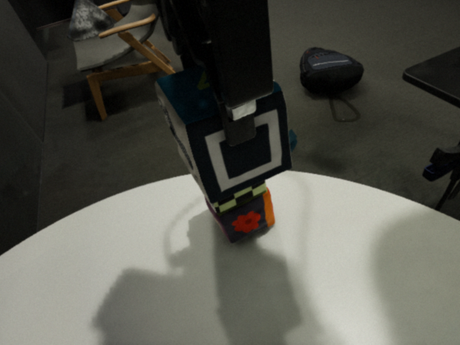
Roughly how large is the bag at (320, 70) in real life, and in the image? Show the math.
Actual size: about 39.4 cm
Opposite edges: (299, 66), (360, 80)
Size in pixels = sqrt((360 - 299)^2 + (80 - 66)^2) = 63 px
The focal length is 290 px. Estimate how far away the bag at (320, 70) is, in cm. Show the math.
Distance = focal length * actual size / size in pixels = 290 * 39.4 / 63 = 181.4 cm
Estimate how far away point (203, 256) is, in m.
0.423
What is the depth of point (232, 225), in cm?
39.7
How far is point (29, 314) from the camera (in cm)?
40.4
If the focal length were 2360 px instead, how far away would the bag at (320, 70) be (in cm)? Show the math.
Distance = focal length * actual size / size in pixels = 2360 * 39.4 / 63 = 1475.9 cm
